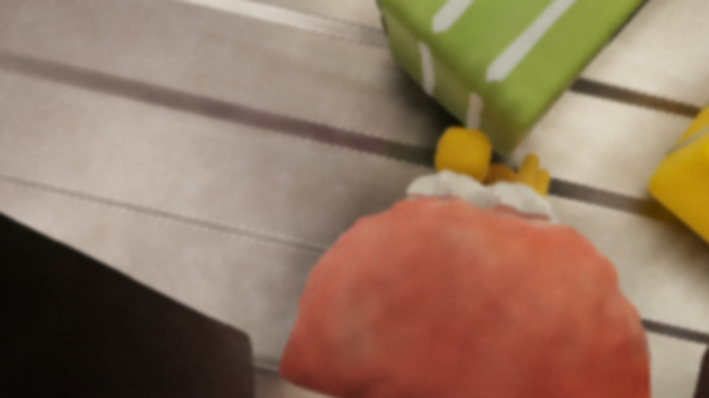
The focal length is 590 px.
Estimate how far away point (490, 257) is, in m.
0.07
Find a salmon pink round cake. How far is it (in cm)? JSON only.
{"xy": [536, 325], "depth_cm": 7.1}
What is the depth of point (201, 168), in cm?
11.7
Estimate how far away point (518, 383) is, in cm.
6.7
